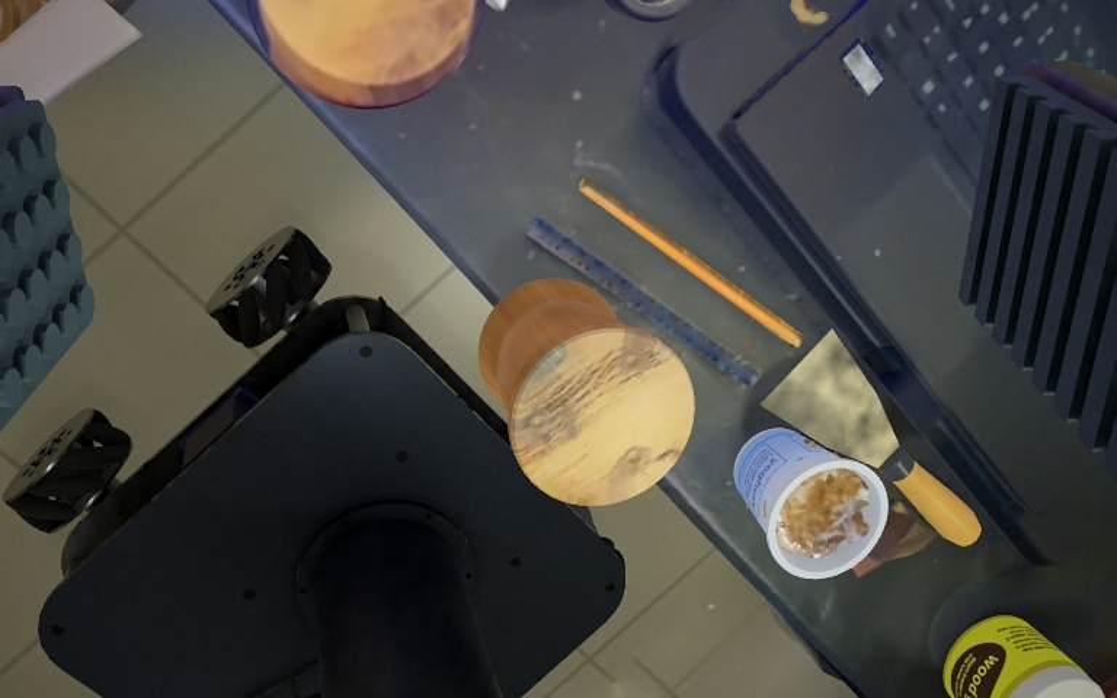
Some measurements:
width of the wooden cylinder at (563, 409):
0.084m
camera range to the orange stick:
0.637m
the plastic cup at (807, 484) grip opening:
0.070m
